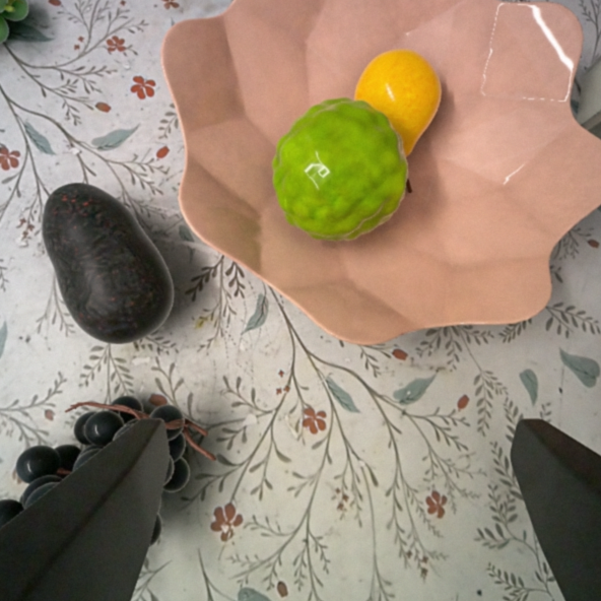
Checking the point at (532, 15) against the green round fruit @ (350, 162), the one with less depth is the green round fruit @ (350, 162).
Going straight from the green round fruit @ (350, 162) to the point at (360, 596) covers 24 cm.
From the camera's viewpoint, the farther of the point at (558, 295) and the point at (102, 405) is the point at (558, 295).
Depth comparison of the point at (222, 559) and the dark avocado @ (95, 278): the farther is the point at (222, 559).
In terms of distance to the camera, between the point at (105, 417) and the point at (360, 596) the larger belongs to the point at (360, 596).
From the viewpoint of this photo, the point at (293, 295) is 23 cm away.
